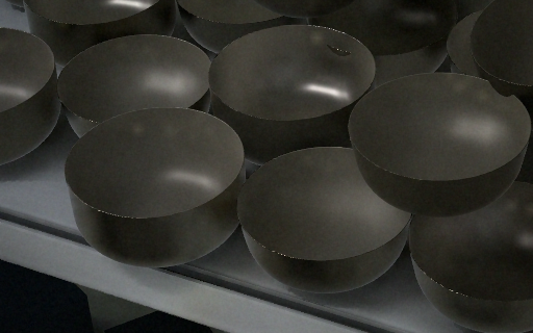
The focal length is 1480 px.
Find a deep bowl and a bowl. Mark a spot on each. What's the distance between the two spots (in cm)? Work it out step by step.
Deep bowl: at (177, 163), depth: about 112.3 cm
Bowl: at (404, 159), depth: about 105.4 cm
Difference in the image plane: about 16.6 cm
Depth difference = 112.3 - 105.4 = 6.9 cm
Total distance = sqrt(difference in the image plane^2 + depth difference^2) = sqrt(16.6^2 + 6.9^2) = 18.0 cm
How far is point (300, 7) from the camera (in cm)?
118.0
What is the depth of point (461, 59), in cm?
120.5
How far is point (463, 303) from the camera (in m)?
0.956
